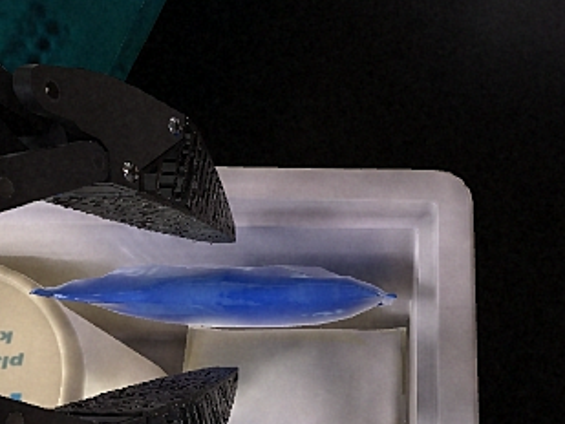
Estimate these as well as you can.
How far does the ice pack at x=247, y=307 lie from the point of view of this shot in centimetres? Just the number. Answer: 18.9
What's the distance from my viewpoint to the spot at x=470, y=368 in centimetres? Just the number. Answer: 16.2
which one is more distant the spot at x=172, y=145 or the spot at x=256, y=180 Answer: spot at x=256, y=180
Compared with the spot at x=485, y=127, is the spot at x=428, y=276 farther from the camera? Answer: no
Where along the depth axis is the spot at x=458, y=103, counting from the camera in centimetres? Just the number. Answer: 42.5
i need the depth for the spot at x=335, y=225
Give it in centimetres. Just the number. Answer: 20.6
